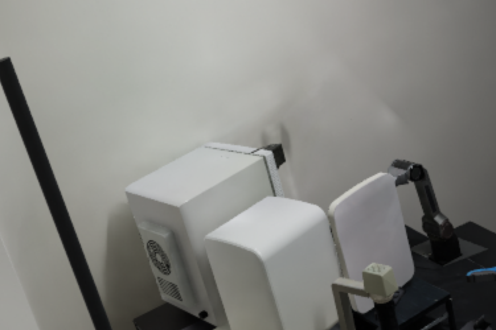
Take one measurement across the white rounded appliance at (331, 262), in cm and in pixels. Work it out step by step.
True size ≈ 60.2 cm
Edge pixels: (221, 297), (407, 239)
Size in the image = √((407 − 221)² + (297 − 239)²) = 195 px
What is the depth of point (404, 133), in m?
2.91
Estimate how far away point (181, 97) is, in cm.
247.6
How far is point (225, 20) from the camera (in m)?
2.50
